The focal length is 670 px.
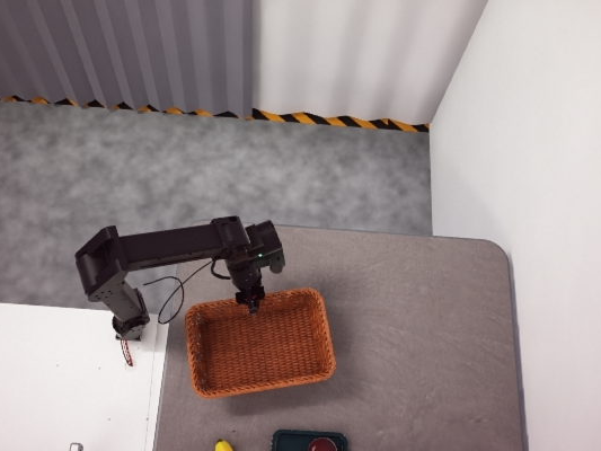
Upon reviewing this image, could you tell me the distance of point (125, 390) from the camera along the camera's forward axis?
145.2cm

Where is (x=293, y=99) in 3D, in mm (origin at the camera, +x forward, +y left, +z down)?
(2534, 26, -472)

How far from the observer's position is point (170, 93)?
2505 mm

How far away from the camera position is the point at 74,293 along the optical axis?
2305 millimetres

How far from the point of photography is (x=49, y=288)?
2307 millimetres

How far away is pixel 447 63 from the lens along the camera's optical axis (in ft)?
7.509

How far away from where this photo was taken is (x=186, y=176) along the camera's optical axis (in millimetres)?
2516

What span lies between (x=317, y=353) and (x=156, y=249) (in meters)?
0.475

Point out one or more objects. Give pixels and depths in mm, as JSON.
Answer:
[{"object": "brown wicker basket", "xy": [214, 369], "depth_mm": 1426}]

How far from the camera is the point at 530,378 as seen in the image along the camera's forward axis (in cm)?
150.5

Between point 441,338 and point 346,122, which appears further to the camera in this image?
point 346,122

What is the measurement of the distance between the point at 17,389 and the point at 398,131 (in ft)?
5.692

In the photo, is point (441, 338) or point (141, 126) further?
point (141, 126)

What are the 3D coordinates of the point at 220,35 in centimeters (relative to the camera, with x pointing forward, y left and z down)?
(218.7, 26.0, -61.8)

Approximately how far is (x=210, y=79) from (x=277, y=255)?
1.207m

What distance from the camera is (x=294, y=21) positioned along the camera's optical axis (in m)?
2.132

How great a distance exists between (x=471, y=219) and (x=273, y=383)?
93.0 centimetres

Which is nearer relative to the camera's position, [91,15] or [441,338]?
[441,338]
